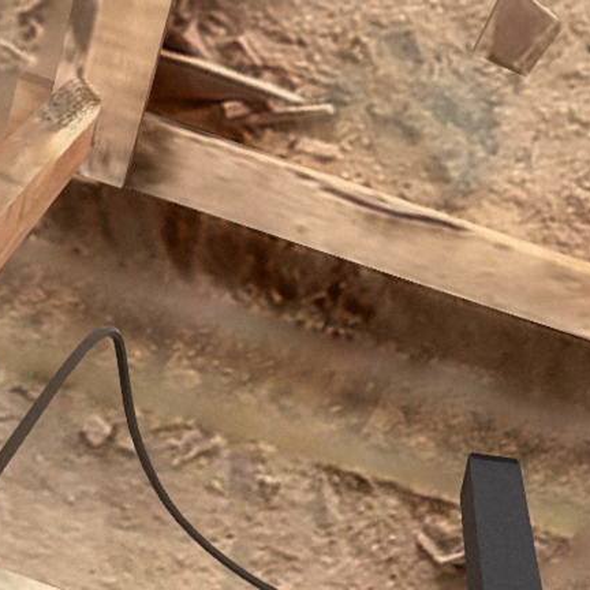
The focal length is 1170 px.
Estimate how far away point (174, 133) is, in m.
0.830
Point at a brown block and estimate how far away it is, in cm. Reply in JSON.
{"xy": [527, 26], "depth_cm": 80.2}
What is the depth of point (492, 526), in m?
0.870
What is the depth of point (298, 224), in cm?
85.7
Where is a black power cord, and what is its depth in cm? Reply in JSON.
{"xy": [94, 339], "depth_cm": 79.3}
